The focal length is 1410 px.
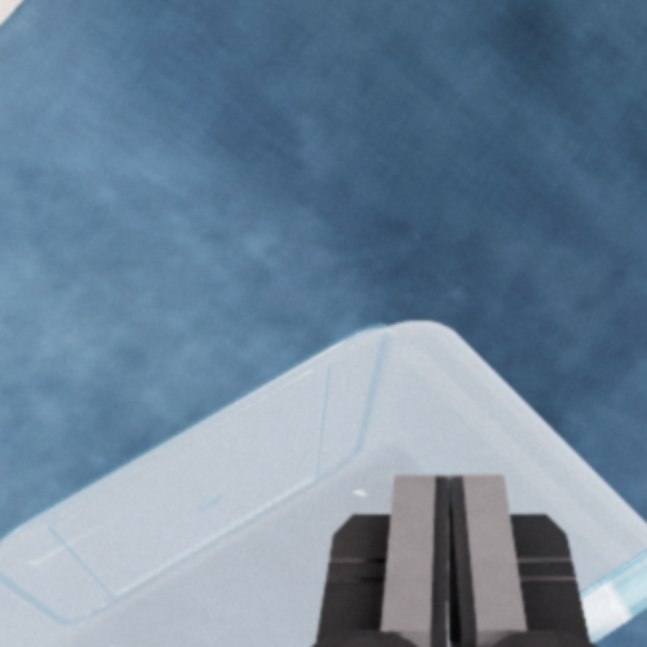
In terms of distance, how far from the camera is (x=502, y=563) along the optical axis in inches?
5.90

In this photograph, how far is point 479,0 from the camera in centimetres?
34.3

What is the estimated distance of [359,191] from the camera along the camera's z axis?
33.3 cm

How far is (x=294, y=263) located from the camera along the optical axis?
1.078ft

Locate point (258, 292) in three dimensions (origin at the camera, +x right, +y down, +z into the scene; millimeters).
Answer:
(-15, -7, 327)

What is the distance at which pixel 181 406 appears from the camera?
0.321m

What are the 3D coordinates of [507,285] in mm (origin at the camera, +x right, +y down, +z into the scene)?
(44, -9, 336)

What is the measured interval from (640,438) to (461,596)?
20.2 centimetres

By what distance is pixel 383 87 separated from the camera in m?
0.337

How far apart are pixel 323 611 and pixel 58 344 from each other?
181 mm

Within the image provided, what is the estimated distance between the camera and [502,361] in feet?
1.093

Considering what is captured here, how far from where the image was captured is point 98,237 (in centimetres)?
32.3

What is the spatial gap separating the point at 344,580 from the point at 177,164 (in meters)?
0.187

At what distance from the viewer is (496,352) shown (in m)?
0.333

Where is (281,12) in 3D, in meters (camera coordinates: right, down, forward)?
(-0.010, -0.072, 0.336)
